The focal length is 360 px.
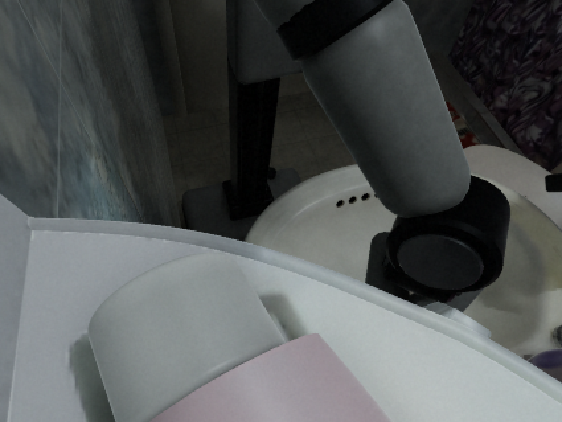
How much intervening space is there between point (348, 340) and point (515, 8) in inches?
76.21

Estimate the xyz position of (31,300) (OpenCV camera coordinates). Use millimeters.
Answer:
(-79, 28, 98)

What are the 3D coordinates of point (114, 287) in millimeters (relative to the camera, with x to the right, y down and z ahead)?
(-54, 25, 105)

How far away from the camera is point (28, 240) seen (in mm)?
109

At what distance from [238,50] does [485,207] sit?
47.3 cm

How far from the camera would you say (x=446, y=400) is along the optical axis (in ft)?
0.34

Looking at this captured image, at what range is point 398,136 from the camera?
21.7 cm

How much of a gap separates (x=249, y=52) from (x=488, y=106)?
5.351ft

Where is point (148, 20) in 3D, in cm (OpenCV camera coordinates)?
(-53.3, -74.9, 135.7)

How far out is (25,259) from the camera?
0.344 feet

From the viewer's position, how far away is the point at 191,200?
1326mm

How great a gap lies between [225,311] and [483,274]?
0.22 meters

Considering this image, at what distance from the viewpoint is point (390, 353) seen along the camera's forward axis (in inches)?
4.25

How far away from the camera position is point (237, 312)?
2.62 inches

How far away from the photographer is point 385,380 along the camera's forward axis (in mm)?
104

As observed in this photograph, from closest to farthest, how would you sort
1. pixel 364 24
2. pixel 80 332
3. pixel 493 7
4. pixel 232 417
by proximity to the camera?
pixel 232 417 → pixel 80 332 → pixel 364 24 → pixel 493 7

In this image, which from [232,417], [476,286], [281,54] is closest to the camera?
[232,417]

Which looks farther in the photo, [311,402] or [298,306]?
[298,306]

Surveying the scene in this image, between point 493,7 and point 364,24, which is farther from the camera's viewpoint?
point 493,7

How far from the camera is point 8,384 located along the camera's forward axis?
0.277ft

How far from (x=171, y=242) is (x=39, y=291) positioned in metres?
0.04

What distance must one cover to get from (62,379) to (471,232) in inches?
8.75

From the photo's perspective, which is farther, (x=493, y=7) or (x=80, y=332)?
(x=493, y=7)
